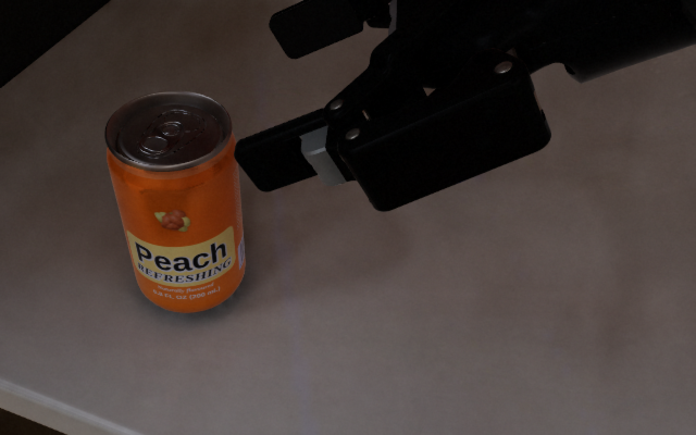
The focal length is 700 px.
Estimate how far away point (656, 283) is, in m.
0.388
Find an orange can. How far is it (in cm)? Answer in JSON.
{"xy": [172, 196], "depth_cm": 28.9}
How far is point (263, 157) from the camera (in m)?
0.243
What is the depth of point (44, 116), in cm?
46.1
